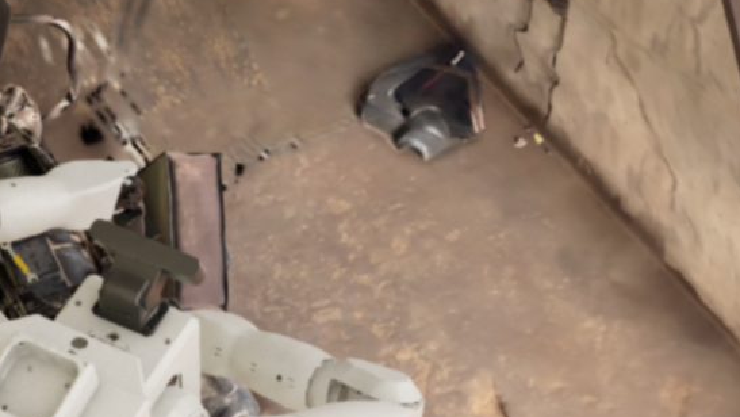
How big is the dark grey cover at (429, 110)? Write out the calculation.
Real size ~ 27.0 cm
Edges: (370, 125), (470, 100)
Apparent size = sqrt((470 - 370)**2 + (125 - 100)**2) = 103 px
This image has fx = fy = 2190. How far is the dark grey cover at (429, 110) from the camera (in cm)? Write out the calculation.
Depth = focal length * real size / apparent size = 2190 * 27.0 / 103 = 574.1 cm
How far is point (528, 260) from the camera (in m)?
5.227
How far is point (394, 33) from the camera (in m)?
5.820
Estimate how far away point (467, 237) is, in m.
5.287
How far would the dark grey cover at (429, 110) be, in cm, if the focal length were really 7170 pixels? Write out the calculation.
Depth = focal length * real size / apparent size = 7170 * 27.0 / 103 = 1879.5 cm
